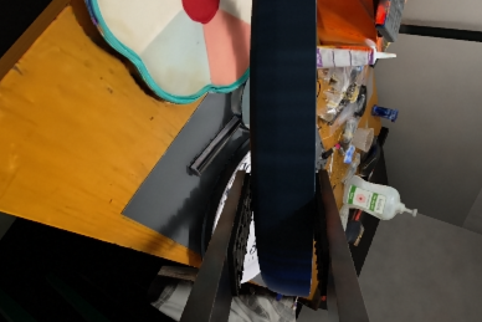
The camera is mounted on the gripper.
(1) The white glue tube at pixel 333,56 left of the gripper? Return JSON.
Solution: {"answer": false}
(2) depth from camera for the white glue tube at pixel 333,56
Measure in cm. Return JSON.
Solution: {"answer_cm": 54.1}
